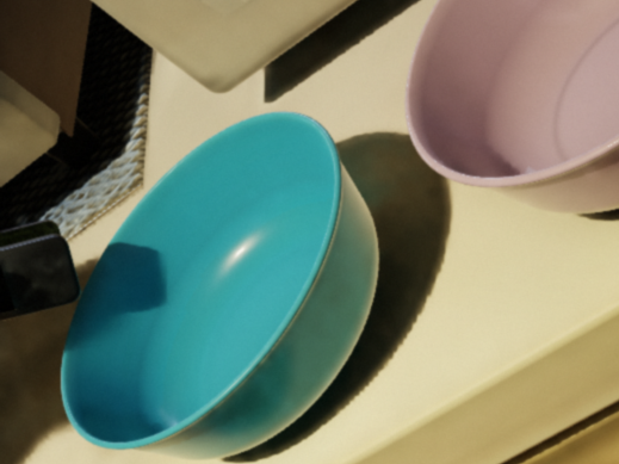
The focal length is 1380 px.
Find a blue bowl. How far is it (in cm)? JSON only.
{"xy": [240, 350], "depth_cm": 44.3}
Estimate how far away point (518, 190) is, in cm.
34.2
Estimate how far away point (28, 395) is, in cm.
53.2
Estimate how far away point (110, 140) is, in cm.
60.2
